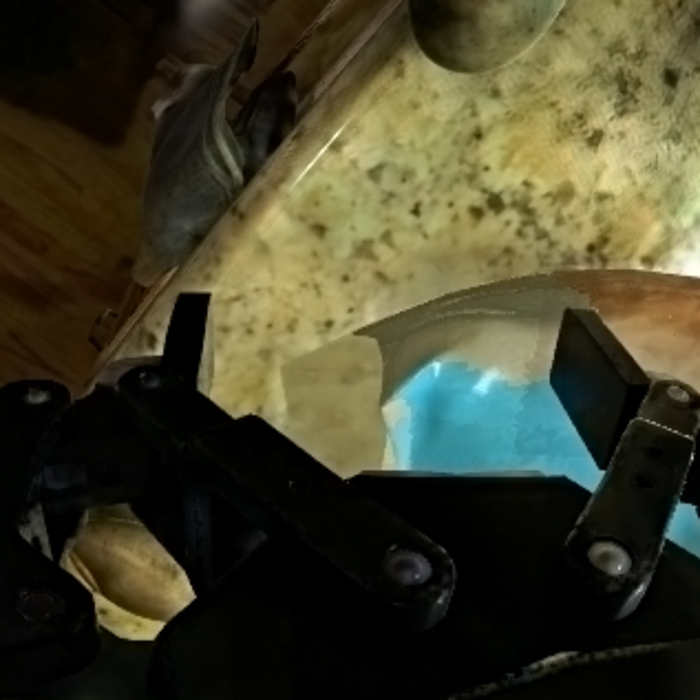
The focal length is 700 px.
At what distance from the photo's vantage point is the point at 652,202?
11.23 inches

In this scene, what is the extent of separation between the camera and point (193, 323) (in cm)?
13.9

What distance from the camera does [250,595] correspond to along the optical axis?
78 mm

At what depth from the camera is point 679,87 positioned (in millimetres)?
261

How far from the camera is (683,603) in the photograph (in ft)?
0.264

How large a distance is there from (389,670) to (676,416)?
75mm

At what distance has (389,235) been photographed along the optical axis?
28.2 centimetres

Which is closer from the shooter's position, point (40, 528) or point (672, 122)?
point (40, 528)

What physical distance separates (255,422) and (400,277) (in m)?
0.201

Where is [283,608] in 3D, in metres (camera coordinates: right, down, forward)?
(-0.007, 0.030, 0.077)

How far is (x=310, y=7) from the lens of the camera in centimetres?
103.9

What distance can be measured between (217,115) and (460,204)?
168mm

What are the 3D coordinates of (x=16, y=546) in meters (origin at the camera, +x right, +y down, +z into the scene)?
(-0.040, 0.025, 0.076)

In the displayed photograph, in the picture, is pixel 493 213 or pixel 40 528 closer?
pixel 40 528

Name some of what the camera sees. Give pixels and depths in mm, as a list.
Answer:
- potato [480,16]: 202 mm

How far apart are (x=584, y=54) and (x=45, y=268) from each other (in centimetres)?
117.1

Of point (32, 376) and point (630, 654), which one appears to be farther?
point (32, 376)

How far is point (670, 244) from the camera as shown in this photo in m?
0.296
